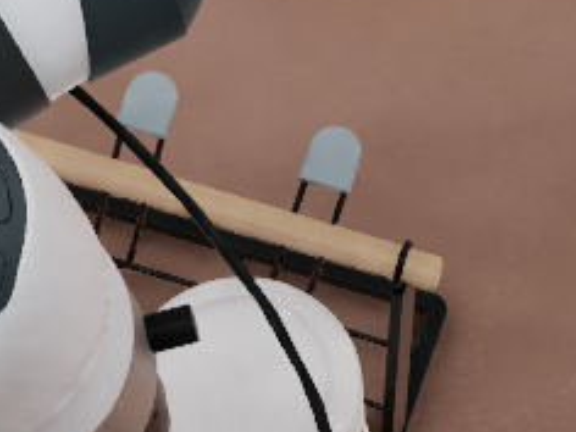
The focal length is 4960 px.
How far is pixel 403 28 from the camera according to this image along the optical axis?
2.052 m

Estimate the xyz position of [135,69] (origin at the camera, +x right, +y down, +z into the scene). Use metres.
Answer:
(-0.063, -0.060, 2.043)

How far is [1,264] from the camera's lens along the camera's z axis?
1380mm

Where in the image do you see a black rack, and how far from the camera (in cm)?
(340, 242), 181.1 cm

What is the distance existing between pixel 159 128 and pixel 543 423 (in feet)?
0.718

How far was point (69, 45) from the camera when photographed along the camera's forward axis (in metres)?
1.457

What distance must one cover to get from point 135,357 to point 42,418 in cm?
5.3

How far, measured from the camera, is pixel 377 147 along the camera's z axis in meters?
2.028

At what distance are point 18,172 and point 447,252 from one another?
0.633m

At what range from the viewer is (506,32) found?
6.732 ft

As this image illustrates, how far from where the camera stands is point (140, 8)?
1456 millimetres

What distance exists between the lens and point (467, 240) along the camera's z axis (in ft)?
6.595

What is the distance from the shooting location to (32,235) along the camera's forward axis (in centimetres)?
138.5

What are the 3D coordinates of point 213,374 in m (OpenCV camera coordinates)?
(-0.027, 0.058, 1.811)

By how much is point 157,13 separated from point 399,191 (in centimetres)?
56.8
